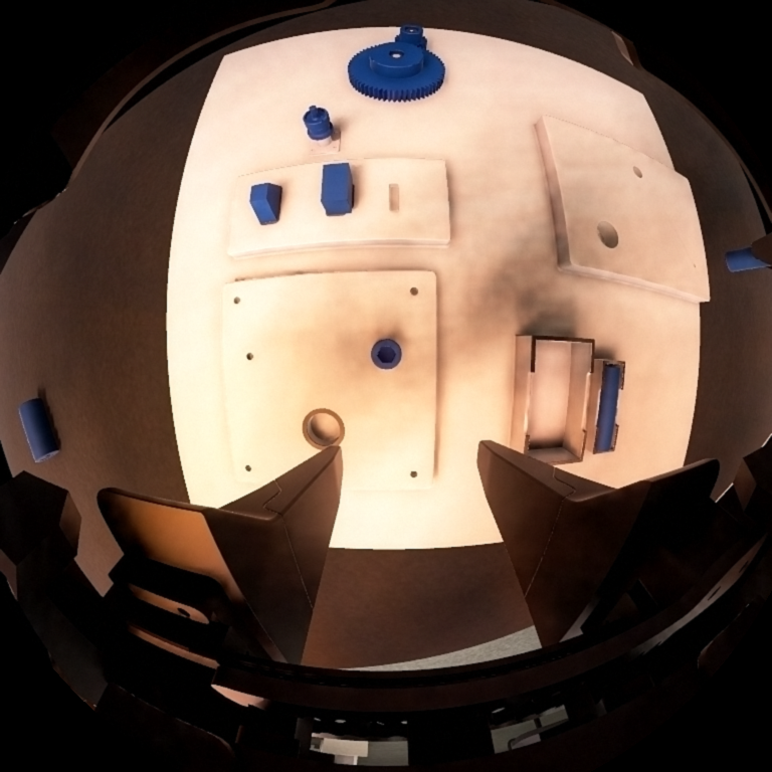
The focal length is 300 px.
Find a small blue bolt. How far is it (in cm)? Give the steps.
Pixel: (382, 356)
Edges: (376, 343), (396, 364)
Apparent span = sqrt((396 - 376)**2 + (364 - 343)**2) = 29 px
True span ~ 1.2 cm
Distance = focal length * true span / apparent span = 300 * 1.2 / 29 = 12.4 cm
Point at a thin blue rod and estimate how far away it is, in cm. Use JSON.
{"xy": [605, 424], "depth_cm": 13.9}
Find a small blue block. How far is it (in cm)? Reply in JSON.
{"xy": [269, 200], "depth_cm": 11.8}
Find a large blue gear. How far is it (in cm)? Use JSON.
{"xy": [423, 72], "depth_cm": 11.3}
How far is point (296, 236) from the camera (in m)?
0.133
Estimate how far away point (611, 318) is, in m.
0.144
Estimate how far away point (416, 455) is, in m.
0.148
